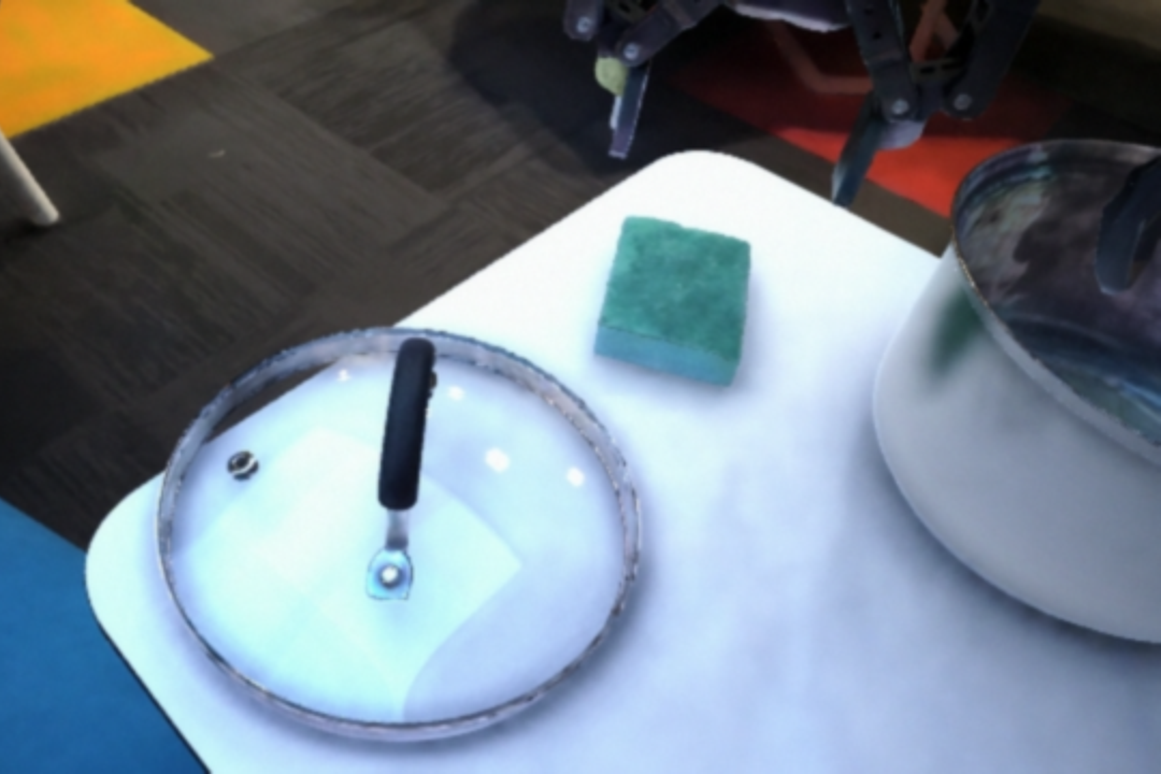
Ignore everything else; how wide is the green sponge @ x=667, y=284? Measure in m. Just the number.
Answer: 0.061
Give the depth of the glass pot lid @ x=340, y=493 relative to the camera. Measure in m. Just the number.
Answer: 0.307
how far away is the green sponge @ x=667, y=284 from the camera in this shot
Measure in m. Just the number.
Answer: 0.408
